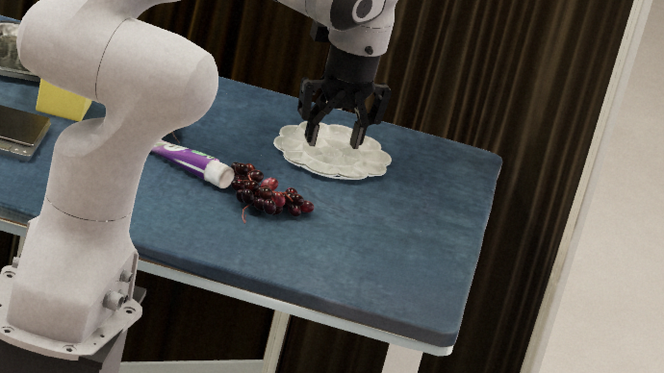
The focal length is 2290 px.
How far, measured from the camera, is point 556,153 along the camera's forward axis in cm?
353.9

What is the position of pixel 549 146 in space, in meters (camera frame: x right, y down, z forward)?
(0.336, -0.062, 3.546)

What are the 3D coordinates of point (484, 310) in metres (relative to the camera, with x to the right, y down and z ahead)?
(0.246, 0.201, 3.704)

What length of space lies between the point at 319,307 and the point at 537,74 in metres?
0.671

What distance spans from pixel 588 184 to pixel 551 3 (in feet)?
0.923

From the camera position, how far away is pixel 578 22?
3462 millimetres

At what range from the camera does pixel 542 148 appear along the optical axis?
11.669 ft

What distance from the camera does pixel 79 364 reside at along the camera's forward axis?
2.863m

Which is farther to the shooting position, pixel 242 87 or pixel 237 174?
pixel 242 87

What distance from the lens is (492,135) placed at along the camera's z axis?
3619 mm

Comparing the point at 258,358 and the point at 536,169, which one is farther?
the point at 258,358

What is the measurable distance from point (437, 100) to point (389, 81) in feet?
0.339

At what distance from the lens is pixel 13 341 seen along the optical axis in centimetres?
277.2

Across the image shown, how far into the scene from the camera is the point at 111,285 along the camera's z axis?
282.3cm

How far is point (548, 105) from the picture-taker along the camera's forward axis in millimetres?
3531

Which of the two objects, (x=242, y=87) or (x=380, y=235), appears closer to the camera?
(x=380, y=235)

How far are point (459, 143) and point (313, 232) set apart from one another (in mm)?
455
